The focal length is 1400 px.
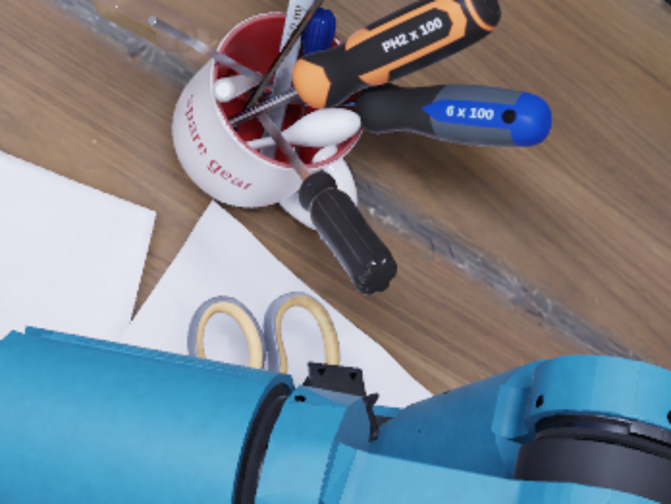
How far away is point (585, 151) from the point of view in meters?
0.97

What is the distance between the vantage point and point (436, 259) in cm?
89.9

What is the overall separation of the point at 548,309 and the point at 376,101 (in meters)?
0.23

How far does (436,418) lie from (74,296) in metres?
0.35

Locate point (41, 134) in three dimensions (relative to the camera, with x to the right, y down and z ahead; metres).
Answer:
(-0.172, -0.069, 0.812)

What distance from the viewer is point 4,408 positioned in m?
0.43

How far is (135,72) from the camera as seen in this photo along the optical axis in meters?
0.85

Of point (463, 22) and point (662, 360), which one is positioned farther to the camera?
point (662, 360)

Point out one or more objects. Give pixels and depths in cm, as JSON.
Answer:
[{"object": "black screwdriver", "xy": [326, 209], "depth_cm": 70.8}, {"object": "hex key", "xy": [284, 51], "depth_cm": 78.8}]

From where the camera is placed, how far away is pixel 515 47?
0.97m

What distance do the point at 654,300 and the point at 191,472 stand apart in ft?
1.98

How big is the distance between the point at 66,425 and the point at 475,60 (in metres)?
0.58

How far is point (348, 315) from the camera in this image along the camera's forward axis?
863mm

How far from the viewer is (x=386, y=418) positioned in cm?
56.1

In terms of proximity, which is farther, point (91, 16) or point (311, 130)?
point (91, 16)

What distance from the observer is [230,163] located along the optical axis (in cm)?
78.9

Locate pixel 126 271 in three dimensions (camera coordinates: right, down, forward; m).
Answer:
(-0.121, 0.011, 0.805)
